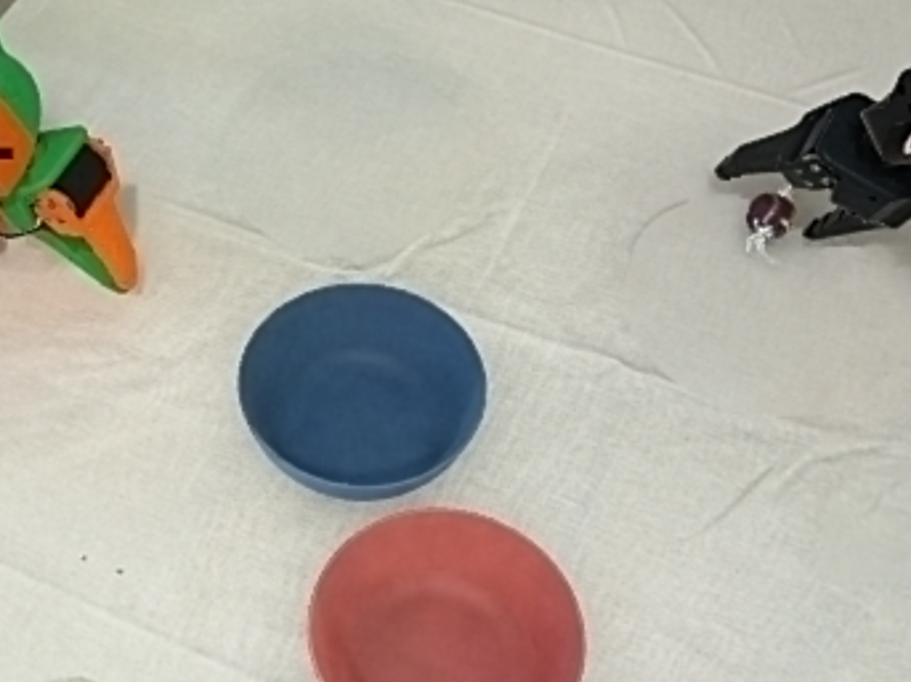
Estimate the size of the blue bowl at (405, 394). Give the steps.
Actual size ≈ 12.7 cm
Edges: (239, 392), (485, 392)
Size in pixels = 485 - 239 = 246 px
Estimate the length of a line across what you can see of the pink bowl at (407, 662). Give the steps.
Actual size ≈ 12.7 cm
Edges: (308, 638), (586, 638)
Size in pixels = 586 - 308 = 278 px
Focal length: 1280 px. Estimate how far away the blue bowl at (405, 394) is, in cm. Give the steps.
Distance from the camera = focal length * actual size / size in pixels = 1280 * 12.7 / 246 = 66.1 cm
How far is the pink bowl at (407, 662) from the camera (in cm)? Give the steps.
Distance from the camera = focal length * actual size / size in pixels = 1280 * 12.7 / 278 = 58.5 cm
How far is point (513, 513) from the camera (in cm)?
66.6
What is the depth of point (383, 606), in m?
0.634
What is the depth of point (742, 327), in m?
0.728
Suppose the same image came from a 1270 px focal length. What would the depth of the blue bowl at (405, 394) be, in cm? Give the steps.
Distance from the camera = focal length * actual size / size in pixels = 1270 * 12.7 / 246 = 65.6 cm
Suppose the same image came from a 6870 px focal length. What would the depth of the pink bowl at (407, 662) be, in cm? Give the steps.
Distance from the camera = focal length * actual size / size in pixels = 6870 * 12.7 / 278 = 313.8 cm
